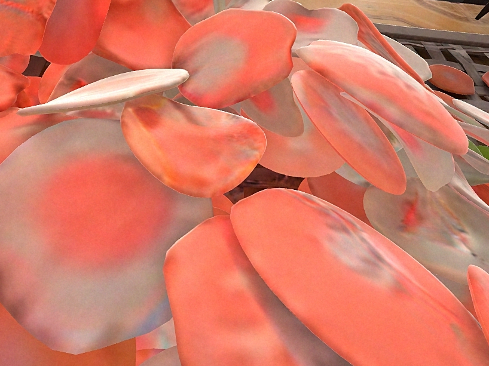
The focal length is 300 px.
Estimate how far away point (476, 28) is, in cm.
51.9
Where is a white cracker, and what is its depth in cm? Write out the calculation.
Location: (122, 85)
Endpoints: (21, 115), (185, 70)
Apparent size = √((185 − 21)² + (115 − 70)²) = 170 px
True size ≈ 6.2 cm
Depth = focal length × true size ÷ apparent size = 300 × 6.2 ÷ 170 = 10.9 cm
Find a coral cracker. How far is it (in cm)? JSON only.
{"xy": [243, 57], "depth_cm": 13.6}
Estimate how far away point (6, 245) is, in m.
0.072
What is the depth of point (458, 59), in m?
0.420
